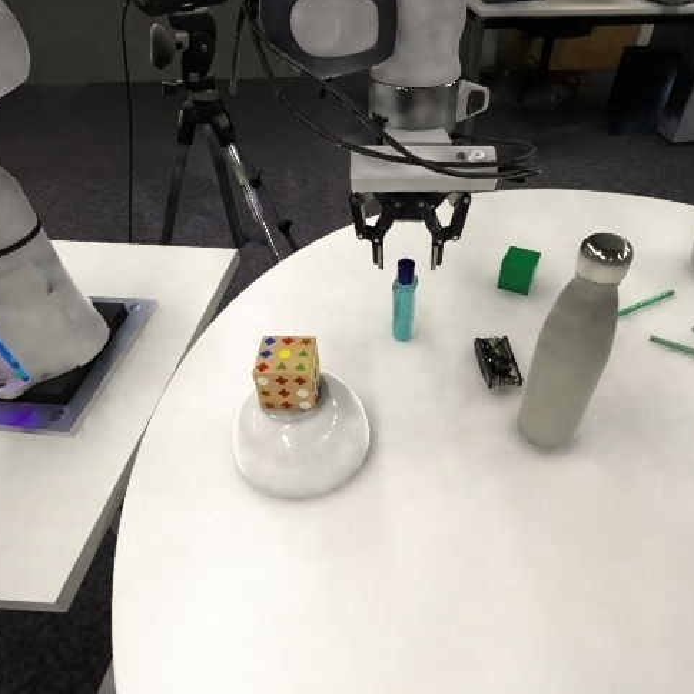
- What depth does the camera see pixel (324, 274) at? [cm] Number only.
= 82.9
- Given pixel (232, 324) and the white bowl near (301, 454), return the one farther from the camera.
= pixel (232, 324)
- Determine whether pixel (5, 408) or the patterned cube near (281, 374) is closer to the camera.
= patterned cube near (281, 374)
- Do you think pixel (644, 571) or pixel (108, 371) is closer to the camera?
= pixel (644, 571)
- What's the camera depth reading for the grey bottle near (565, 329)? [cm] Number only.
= 44.4
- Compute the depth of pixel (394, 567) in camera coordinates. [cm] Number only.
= 47.2
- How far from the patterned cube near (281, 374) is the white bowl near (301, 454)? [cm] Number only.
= 8.7
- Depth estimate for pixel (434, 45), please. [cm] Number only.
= 43.6
